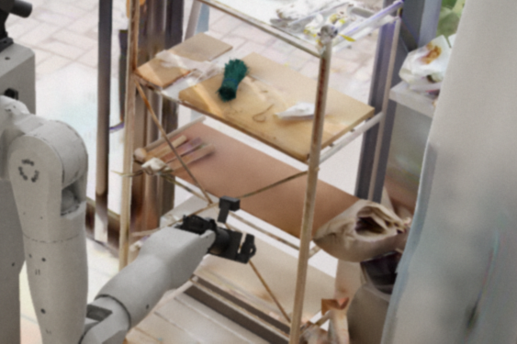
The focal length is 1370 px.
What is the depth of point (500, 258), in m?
2.91
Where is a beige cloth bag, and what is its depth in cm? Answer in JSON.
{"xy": [363, 220], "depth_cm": 325.8}
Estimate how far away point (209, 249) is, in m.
3.02
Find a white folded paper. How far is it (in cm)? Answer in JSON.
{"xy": [305, 109], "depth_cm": 335.0}
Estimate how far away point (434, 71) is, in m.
3.15
